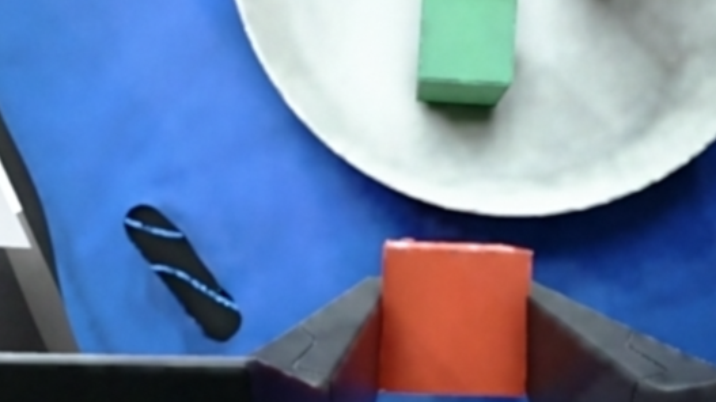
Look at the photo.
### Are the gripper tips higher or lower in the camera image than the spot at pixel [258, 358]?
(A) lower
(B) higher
B

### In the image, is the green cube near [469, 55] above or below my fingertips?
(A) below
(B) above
B

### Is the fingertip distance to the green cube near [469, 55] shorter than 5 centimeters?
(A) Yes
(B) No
B

